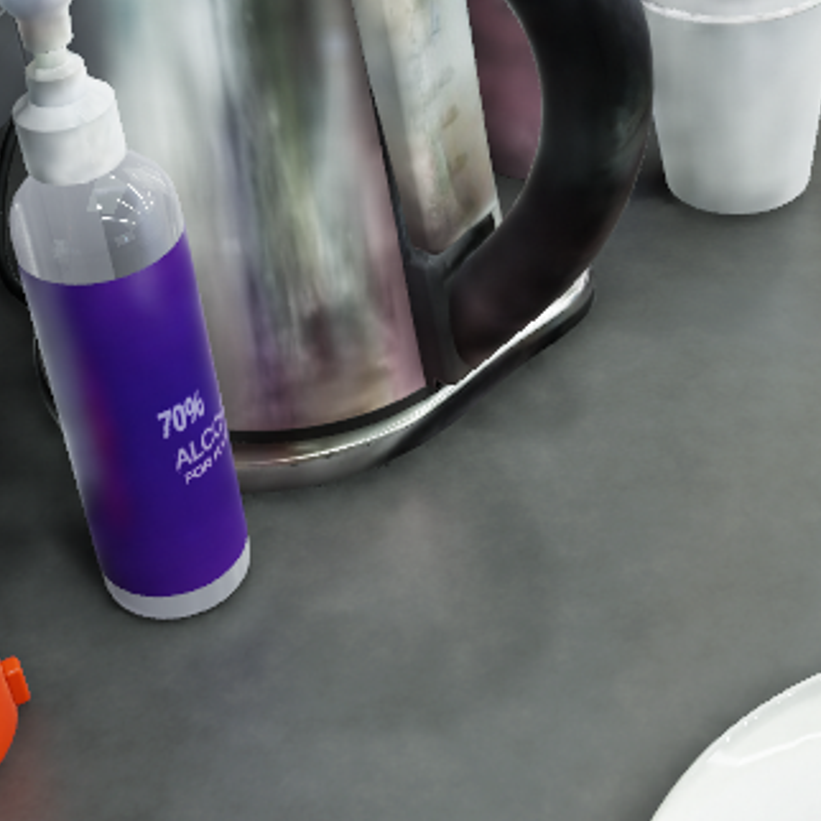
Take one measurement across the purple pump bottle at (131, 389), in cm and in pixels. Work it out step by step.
Real span ≈ 4.6 cm
Opposite edges: (56, 410), (214, 368)
Span in the image = √((214 − 56)² + (410 − 368)²) = 163 px
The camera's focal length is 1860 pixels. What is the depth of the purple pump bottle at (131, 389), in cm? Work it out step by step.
Distance = focal length × real span / span in the image = 1860 × 4.6 / 163 = 52.5 cm
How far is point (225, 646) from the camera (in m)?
0.56
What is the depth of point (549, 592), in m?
0.56
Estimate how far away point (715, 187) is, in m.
0.70
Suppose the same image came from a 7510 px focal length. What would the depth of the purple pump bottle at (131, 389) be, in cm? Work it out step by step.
Distance = focal length × real span / span in the image = 7510 × 4.6 / 163 = 211.9 cm
